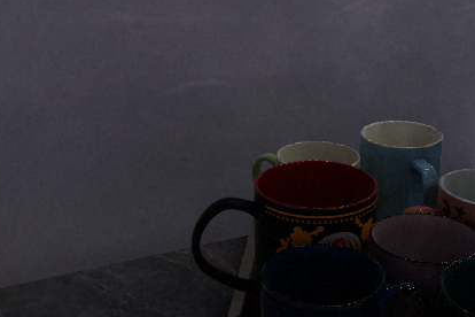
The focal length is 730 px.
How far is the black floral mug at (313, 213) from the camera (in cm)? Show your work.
Actual size ~ 16.0 cm
Edge pixels: (209, 276), (373, 178)
Apparent size = sqrt((373 - 209)**2 + (276 - 178)**2) = 191 px
Distance = focal length * actual size / apparent size = 730 * 16.0 / 191 = 61.2 cm
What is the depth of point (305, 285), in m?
0.566
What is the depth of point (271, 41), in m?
0.800
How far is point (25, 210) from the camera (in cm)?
71.8
